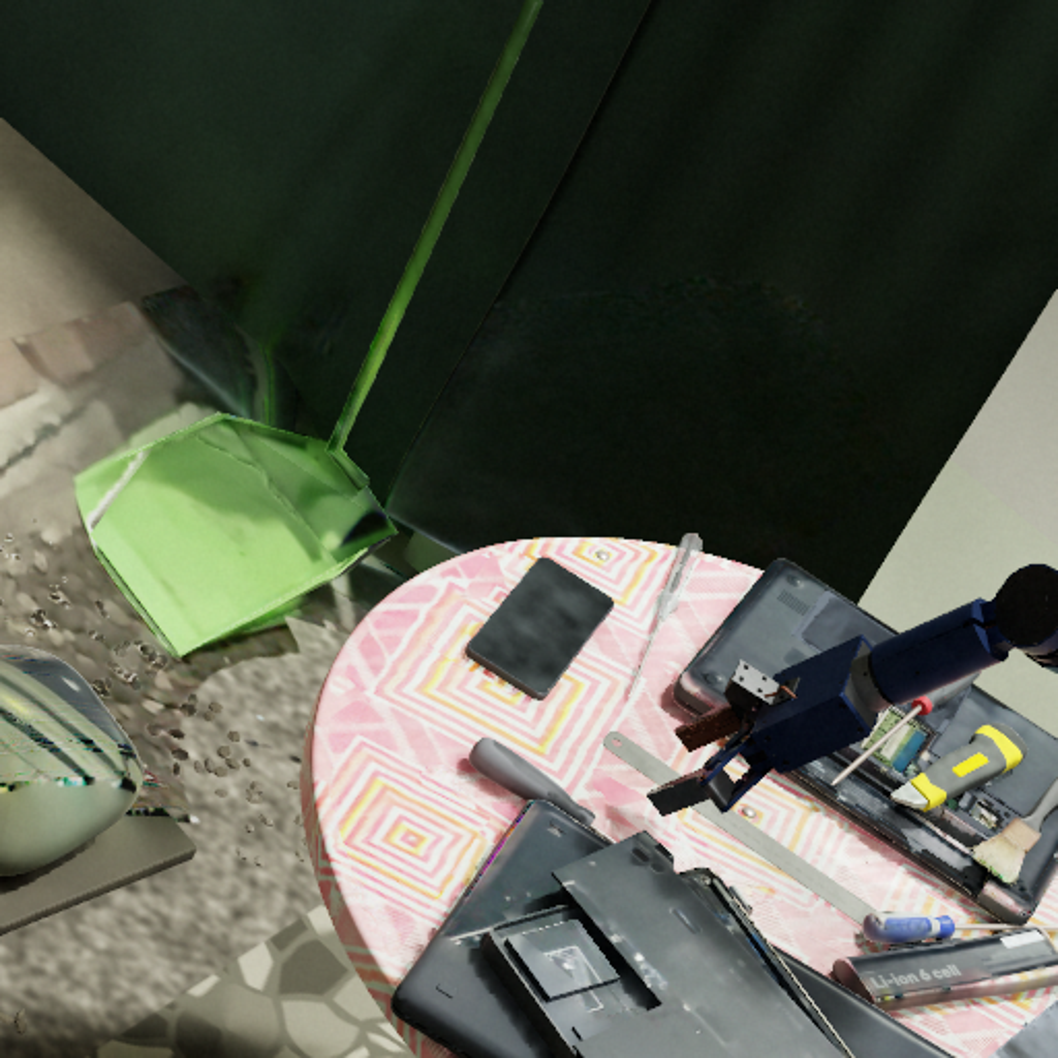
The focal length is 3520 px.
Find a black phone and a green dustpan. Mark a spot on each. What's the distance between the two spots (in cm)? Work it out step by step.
Black phone: at (540, 656), depth ≈ 278.6 cm
Green dustpan: at (257, 525), depth ≈ 380.9 cm
Offset in the image plane ≈ 32.1 cm
Depth offset = 380.9 − 278.6 = 102.3 cm
Total distance = √(offset in the image plane² + depth offset²) = √(32.1² + 102.3²) = 107.2 cm
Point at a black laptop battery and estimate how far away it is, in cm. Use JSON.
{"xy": [992, 976], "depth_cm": 269.8}
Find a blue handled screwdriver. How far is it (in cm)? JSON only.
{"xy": [870, 926], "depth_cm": 268.9}
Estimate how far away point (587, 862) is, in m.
2.552
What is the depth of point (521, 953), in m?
2.469
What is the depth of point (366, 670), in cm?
270.5
